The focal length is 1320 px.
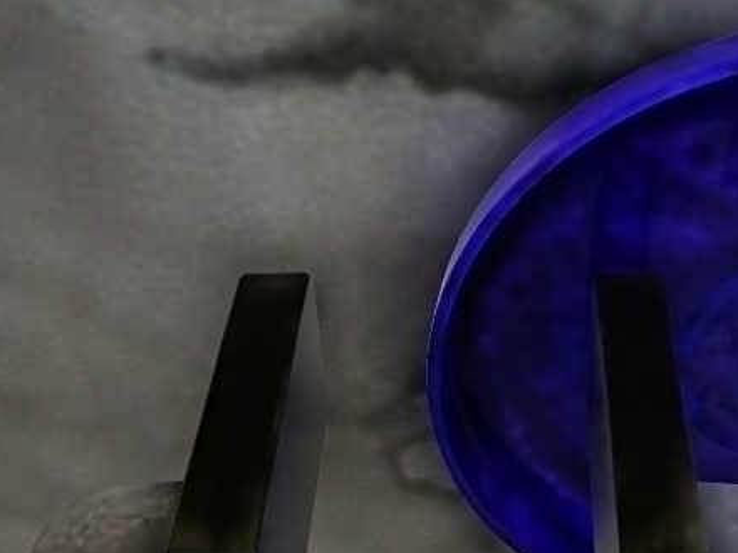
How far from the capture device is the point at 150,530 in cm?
11.2

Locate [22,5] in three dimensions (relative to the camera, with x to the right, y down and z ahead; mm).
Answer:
(-33, -26, 130)

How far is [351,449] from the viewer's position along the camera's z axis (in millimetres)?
165

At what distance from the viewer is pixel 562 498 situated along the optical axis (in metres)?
0.164

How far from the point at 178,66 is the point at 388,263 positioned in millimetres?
32

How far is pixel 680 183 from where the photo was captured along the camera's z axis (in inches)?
5.23

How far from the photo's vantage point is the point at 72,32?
5.18 inches

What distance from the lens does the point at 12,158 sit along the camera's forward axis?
141 millimetres

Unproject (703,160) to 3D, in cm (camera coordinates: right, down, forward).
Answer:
(3.4, -1.2, 13.1)

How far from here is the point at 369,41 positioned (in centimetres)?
12.9

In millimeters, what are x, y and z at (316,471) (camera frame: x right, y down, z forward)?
(-5, 20, 138)

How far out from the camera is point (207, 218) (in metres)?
0.144

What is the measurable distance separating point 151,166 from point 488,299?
3.9 centimetres

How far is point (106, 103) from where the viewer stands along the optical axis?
0.136 meters
